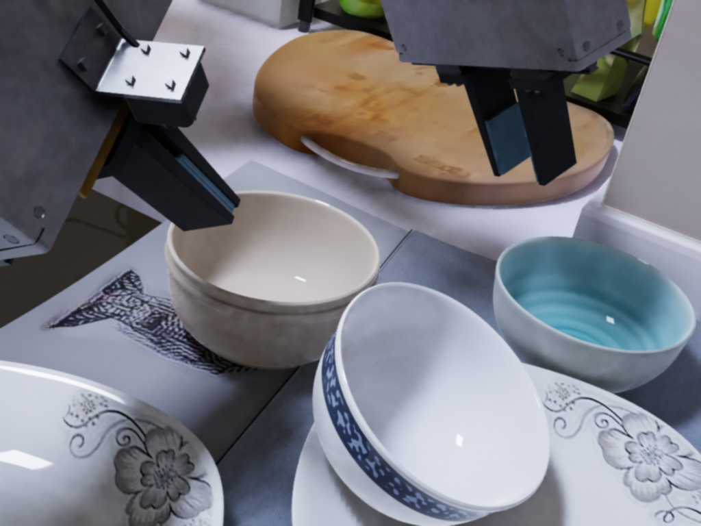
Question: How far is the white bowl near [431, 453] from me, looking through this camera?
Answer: 0.445 m

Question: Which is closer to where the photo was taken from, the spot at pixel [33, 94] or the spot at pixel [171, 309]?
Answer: The spot at pixel [33, 94]

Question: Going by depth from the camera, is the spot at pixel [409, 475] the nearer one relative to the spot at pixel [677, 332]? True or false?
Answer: True

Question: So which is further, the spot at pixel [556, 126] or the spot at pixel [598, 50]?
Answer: The spot at pixel [556, 126]

